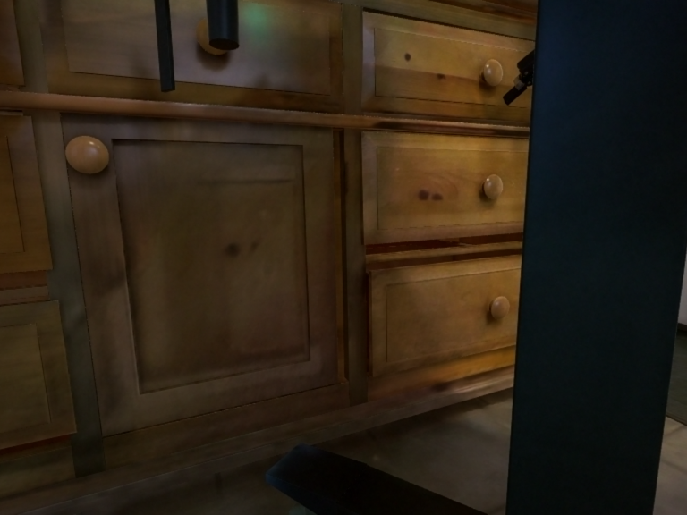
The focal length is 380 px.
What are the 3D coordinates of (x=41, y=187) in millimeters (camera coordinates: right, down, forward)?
(-375, -87, 459)

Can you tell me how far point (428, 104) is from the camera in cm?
67.5

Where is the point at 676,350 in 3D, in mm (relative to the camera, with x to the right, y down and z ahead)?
(959, 267, 1114)

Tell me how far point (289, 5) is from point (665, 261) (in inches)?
21.98

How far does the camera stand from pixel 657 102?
0.804 feet

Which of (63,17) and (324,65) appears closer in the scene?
(63,17)

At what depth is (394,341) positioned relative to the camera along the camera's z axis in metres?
0.660

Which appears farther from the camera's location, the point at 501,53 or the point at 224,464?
the point at 501,53

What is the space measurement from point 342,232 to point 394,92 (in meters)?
0.253

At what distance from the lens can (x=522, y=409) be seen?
0.312 meters

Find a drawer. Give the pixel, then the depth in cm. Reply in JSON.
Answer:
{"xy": [456, 168], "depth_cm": 70.2}

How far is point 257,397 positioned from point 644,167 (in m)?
0.574

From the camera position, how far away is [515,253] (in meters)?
0.976

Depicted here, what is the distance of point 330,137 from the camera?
0.609 metres

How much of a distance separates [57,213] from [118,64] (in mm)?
204

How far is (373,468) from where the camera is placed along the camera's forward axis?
46.3 centimetres

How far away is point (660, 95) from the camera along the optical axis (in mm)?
244

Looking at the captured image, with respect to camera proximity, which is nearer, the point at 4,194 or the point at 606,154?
the point at 606,154
